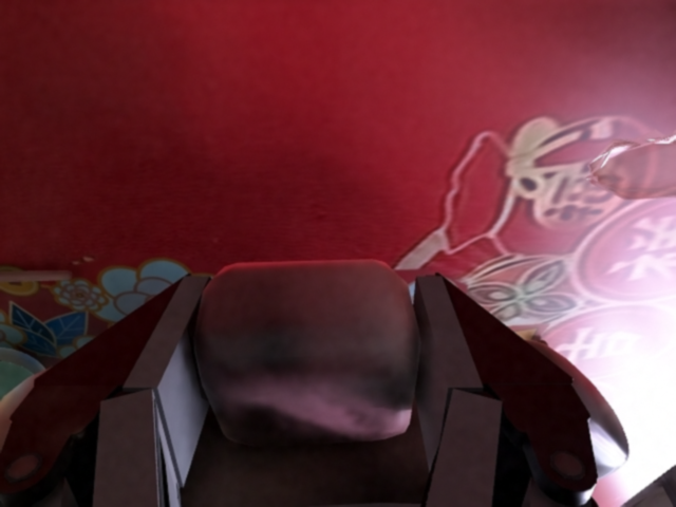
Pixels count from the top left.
| depth of the pink chopstick located at (48, 276) (cm) | 18.6 |
| measured depth of the spot at (484, 102) (cm) | 15.0 |
| depth to the spot at (560, 407) (cm) | 7.5 |
